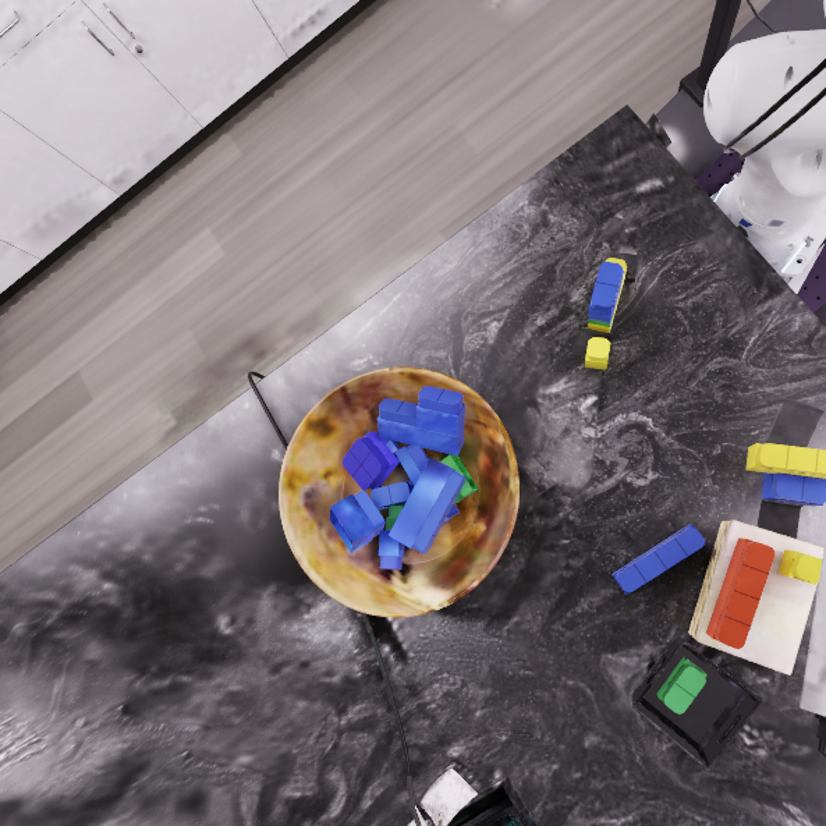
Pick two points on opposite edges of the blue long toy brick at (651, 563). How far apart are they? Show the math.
Actual size ~ 12.4 cm
Edge pixels: (619, 584), (699, 533)
Apparent size = sqrt((699 - 619)**2 + (584 - 533)**2) = 95 px
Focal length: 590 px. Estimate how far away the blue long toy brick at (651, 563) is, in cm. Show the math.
Distance from the camera = focal length * actual size / apparent size = 590 * 12.4 / 95 = 77.0 cm
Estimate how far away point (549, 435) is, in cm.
87.4
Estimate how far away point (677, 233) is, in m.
0.87
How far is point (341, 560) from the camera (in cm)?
87.7
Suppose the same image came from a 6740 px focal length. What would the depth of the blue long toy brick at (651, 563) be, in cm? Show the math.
Distance from the camera = focal length * actual size / apparent size = 6740 * 12.4 / 95 = 879.7 cm
